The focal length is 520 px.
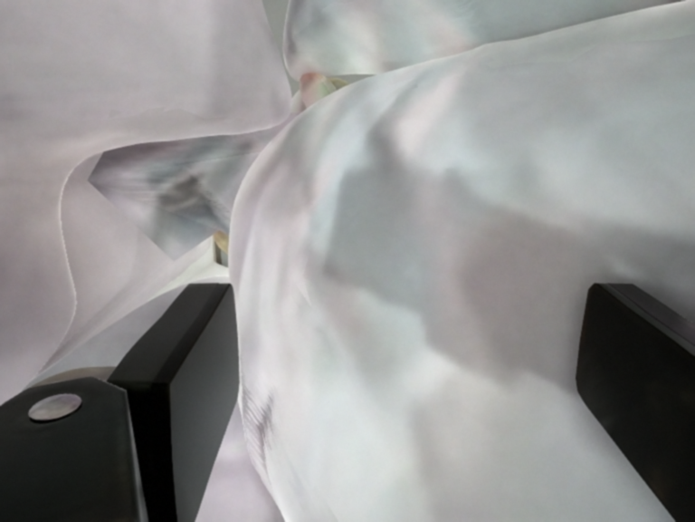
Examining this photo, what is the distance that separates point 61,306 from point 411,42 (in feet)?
0.552

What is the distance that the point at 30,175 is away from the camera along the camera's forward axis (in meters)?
0.186

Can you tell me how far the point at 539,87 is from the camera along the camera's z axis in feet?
0.388

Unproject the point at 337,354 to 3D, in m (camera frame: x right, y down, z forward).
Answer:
(-0.003, 0.026, 0.145)

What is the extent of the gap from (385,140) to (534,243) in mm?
63

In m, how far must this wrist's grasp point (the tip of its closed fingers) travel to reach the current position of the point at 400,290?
0.035

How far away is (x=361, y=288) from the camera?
14.3cm

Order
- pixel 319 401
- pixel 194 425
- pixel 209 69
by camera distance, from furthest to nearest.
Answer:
pixel 209 69 > pixel 319 401 > pixel 194 425

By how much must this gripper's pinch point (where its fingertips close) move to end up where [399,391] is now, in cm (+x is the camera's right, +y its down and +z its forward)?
(0.2, 1.9, 2.5)

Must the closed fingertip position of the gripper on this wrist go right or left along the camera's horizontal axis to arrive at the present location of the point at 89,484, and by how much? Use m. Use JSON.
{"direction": "left", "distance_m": 0.029}

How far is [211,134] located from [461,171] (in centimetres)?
16.4

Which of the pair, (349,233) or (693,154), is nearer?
(693,154)

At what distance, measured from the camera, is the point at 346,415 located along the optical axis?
0.445 ft

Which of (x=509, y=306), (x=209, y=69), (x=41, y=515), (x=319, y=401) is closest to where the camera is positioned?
(x=41, y=515)

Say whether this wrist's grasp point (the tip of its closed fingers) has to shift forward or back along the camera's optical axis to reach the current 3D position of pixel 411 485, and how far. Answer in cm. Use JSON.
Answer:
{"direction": "forward", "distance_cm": 1.8}

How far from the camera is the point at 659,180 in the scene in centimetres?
9.3

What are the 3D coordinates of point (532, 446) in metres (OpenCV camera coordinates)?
(0.035, 0.035, 0.100)

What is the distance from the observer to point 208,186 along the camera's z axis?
28.3 cm

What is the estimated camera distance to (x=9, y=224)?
0.180m

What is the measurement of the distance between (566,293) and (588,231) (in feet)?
0.041

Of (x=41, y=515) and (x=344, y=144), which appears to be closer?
(x=41, y=515)

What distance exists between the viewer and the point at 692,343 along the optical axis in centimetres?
6.6

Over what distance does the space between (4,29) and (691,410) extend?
0.158 m

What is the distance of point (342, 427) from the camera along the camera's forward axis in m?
0.136

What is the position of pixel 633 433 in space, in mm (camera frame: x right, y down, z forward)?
(42, 25, 76)

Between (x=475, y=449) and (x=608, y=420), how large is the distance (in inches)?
1.26

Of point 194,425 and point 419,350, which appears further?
point 419,350
